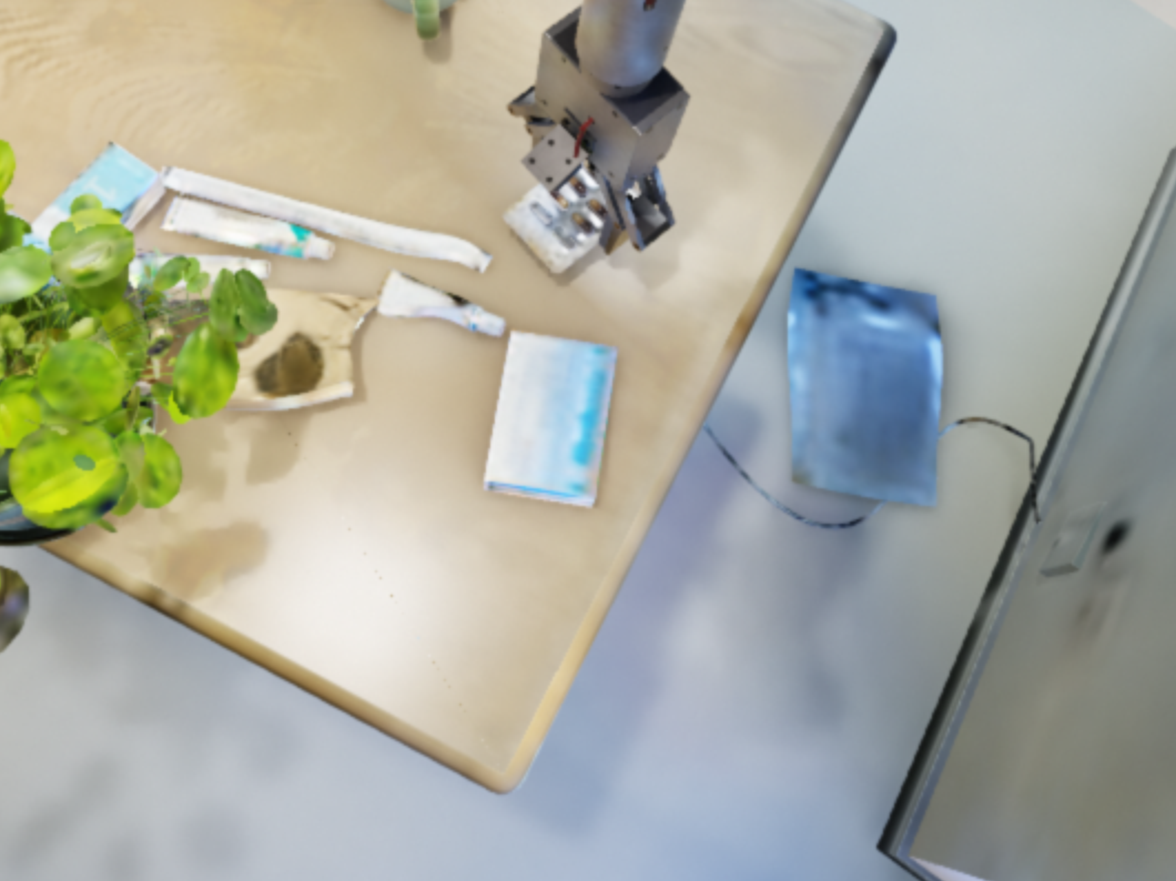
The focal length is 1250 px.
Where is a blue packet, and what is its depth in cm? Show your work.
Position in the image: (868, 402)
Opposite edges: (864, 282), (864, 496)
Apparent span = 496 − 282 = 214 px
Physical span ≈ 28.6 cm
Distance = focal length × physical span / apparent span = 1250 × 28.6 / 214 = 167.1 cm
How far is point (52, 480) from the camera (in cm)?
57.2
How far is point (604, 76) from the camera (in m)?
0.66
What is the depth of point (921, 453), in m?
1.61
